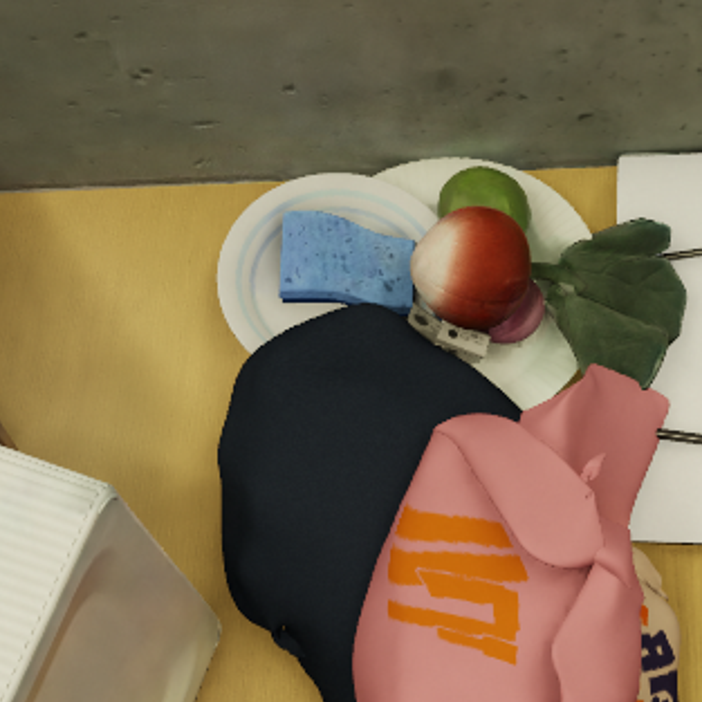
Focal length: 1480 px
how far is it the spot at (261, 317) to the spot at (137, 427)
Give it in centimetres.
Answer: 11.5 centimeters
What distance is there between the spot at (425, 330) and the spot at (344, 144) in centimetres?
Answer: 15.9 centimeters
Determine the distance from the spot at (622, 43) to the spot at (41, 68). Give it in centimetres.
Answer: 39.4 centimeters
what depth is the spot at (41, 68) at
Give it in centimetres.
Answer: 102.4 centimeters
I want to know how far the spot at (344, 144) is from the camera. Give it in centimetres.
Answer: 108.9 centimeters
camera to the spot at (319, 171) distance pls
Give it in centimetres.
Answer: 112.3 centimeters
